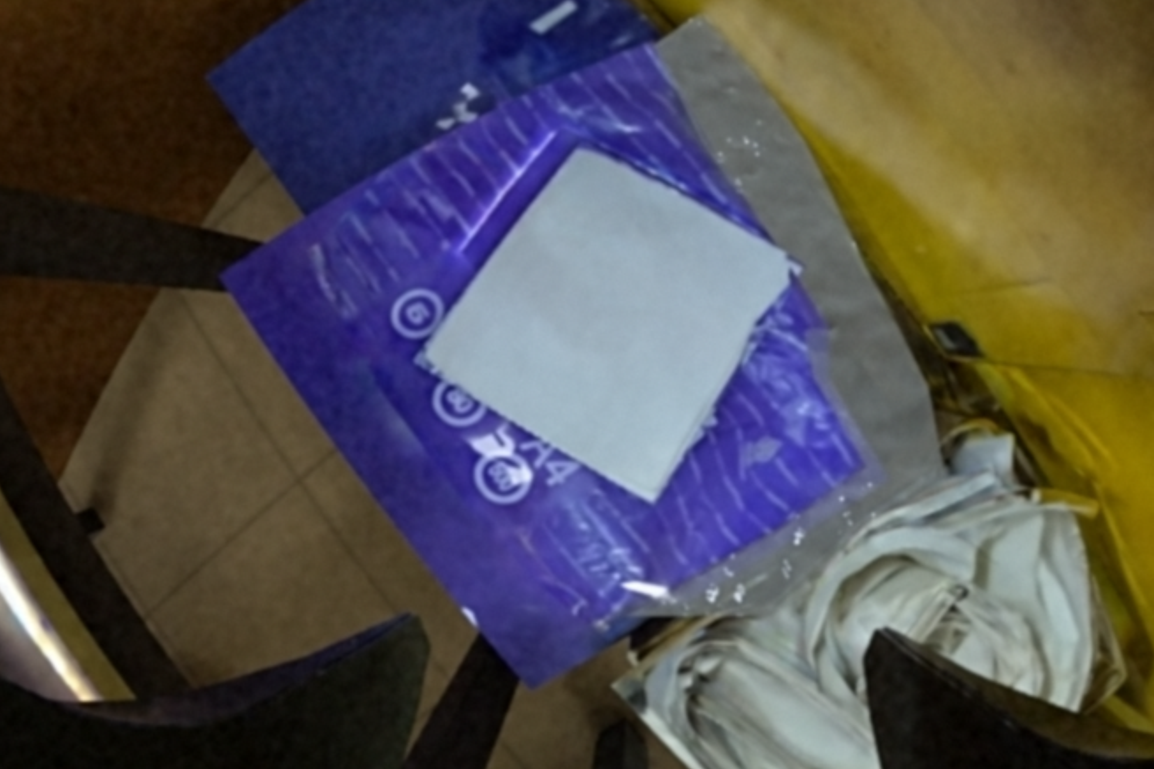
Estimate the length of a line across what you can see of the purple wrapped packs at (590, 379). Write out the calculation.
Physical span: about 40.9 cm
Opposite edges: (387, 515), (840, 213)
Span in the image = sqrt((840 - 387)^2 + (515 - 213)^2) = 544 px
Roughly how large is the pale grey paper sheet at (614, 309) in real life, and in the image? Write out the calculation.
Physical span: about 20.4 cm
Opposite edges: (538, 436), (684, 194)
Span in the image = sqrt((684 - 538)^2 + (436 - 194)^2) = 283 px
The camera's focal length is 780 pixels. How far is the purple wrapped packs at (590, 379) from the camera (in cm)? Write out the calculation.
Depth = focal length * physical span / span in the image = 780 * 40.9 / 544 = 58.6 cm
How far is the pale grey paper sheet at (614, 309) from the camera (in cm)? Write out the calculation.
Depth = focal length * physical span / span in the image = 780 * 20.4 / 283 = 56.2 cm
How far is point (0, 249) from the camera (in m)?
0.338
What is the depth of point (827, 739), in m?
0.538
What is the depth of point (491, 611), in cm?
57.8
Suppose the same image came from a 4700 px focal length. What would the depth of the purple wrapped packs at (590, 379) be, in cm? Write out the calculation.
Depth = focal length * physical span / span in the image = 4700 * 40.9 / 544 = 353.4 cm
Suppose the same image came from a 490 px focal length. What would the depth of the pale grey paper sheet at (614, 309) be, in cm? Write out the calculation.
Depth = focal length * physical span / span in the image = 490 * 20.4 / 283 = 35.3 cm
